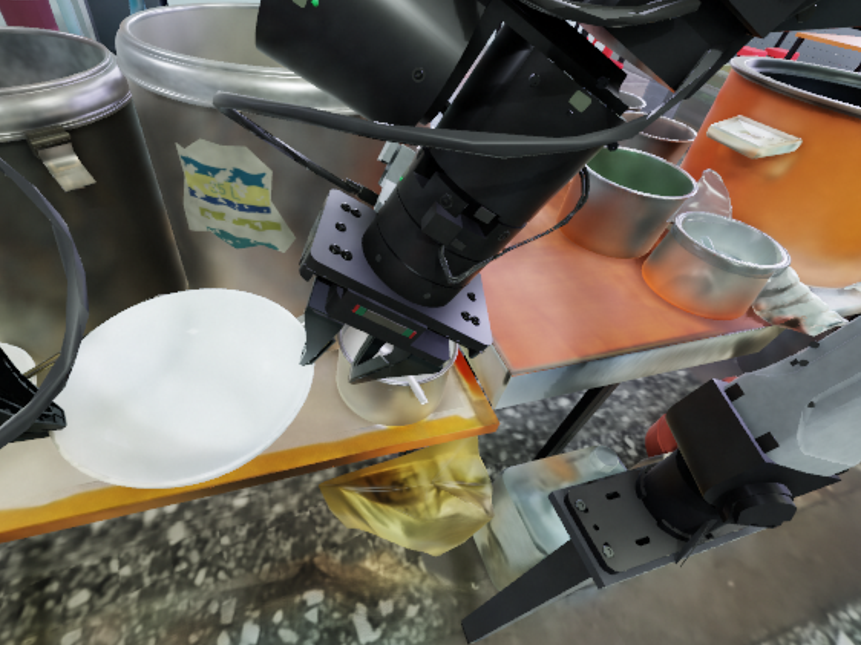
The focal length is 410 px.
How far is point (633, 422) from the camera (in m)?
1.34
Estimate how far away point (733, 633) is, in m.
0.95
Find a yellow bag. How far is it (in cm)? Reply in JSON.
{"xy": [386, 497], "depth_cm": 57.0}
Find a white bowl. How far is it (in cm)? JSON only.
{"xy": [222, 350], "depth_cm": 35.5}
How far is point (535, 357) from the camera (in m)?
0.50
